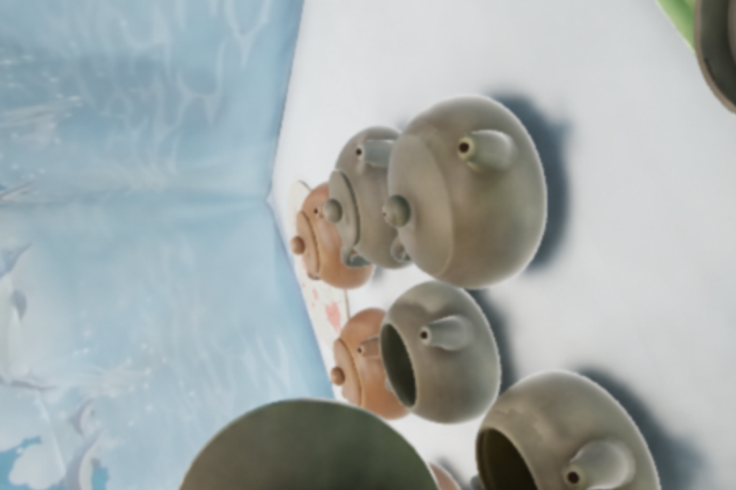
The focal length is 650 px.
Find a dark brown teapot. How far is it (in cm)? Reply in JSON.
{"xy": [508, 194], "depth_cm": 23.5}
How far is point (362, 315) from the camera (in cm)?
44.8
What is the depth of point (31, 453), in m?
0.626
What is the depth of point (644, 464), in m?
0.220
